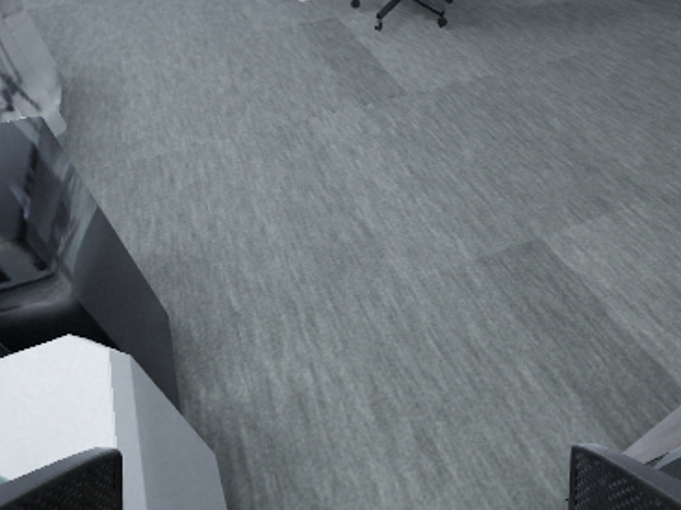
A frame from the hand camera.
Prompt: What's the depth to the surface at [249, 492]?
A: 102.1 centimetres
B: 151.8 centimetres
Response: A

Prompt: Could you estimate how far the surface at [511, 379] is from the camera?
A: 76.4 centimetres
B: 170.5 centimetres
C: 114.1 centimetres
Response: C

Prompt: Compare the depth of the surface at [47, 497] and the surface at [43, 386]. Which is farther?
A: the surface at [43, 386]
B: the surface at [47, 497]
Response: A

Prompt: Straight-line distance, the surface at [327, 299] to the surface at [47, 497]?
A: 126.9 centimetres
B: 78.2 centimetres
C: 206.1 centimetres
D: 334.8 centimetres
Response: A

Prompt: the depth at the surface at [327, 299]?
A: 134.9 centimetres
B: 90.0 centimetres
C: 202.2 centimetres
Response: A

